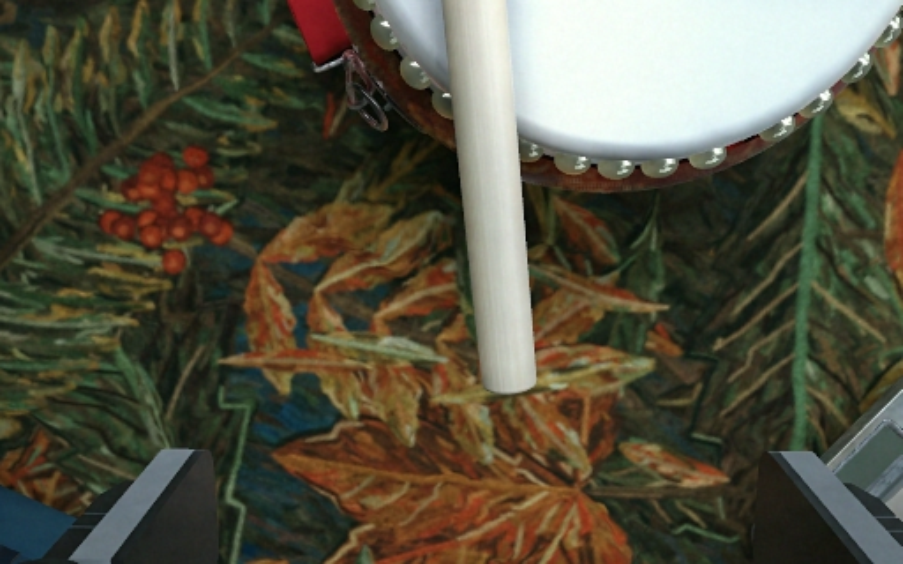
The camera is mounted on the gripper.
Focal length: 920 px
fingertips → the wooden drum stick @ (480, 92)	11.3 centimetres.
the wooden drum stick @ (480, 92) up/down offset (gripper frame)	Up 6.4 centimetres.
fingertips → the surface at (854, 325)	27.5 centimetres.
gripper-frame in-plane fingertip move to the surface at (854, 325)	Right 15.4 centimetres / down 3.0 centimetres.
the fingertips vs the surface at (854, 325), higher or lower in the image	Lower.
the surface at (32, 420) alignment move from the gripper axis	Left 18.7 centimetres / down 7.3 centimetres.
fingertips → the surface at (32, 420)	30.0 centimetres.
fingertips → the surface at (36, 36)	29.2 centimetres.
